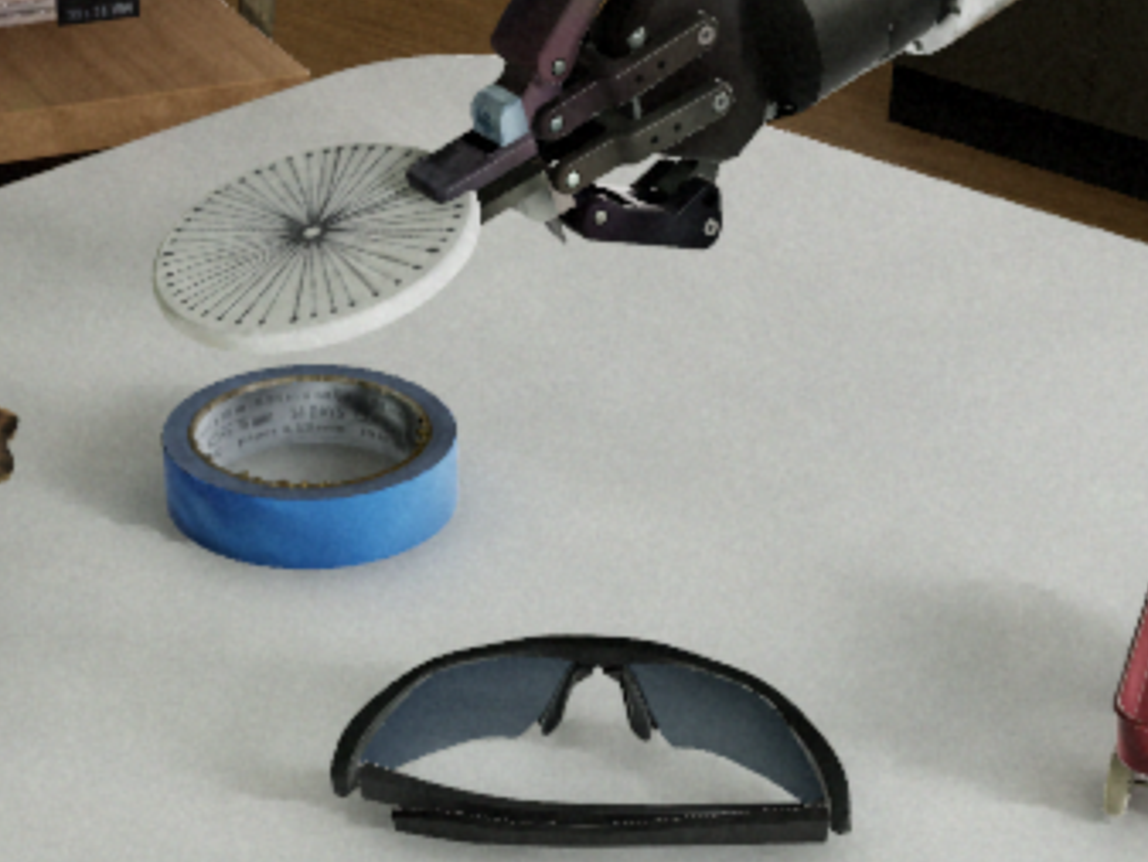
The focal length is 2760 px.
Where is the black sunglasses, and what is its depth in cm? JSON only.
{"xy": [730, 727], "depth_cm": 76.4}
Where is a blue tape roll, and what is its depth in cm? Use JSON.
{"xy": [216, 420], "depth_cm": 90.4}
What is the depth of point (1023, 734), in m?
0.784
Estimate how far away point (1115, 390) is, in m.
0.972
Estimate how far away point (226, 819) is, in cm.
74.5
